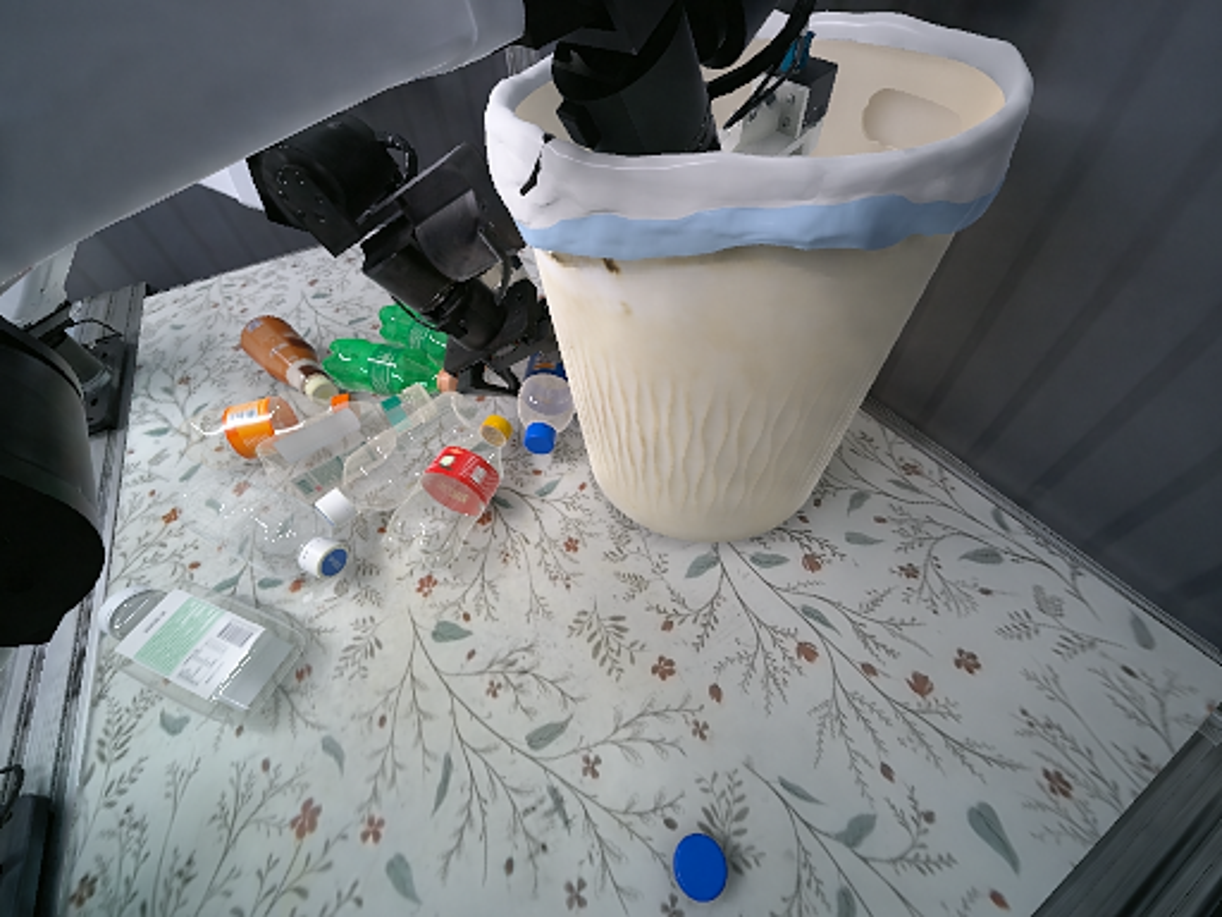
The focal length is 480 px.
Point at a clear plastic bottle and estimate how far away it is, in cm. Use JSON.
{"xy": [418, 526], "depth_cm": 37.9}
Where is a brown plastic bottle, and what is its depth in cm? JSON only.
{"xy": [282, 361], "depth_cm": 55.0}
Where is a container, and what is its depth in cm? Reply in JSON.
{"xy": [953, 108], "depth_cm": 26.9}
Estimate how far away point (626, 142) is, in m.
0.206
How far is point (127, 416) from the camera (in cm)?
58.7
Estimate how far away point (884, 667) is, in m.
0.342
